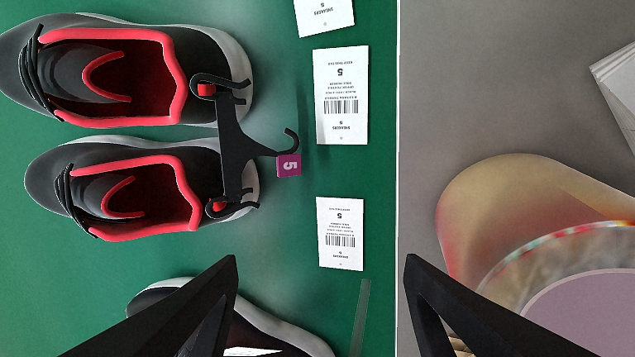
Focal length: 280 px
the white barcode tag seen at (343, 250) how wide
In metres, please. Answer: 0.046 metres
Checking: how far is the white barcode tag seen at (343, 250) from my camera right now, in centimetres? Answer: 29.0 centimetres
